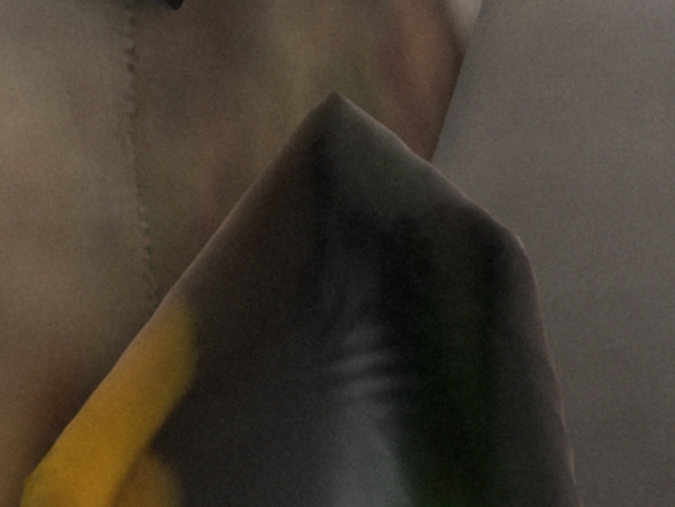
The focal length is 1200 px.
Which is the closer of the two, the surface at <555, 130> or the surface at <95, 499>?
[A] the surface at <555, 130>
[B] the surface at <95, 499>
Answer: [B]
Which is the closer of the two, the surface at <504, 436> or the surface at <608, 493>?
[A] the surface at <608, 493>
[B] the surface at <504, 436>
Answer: [B]
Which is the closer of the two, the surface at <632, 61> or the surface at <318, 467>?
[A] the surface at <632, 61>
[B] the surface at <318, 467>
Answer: [B]
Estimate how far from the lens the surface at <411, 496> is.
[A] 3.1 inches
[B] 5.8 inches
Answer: [B]
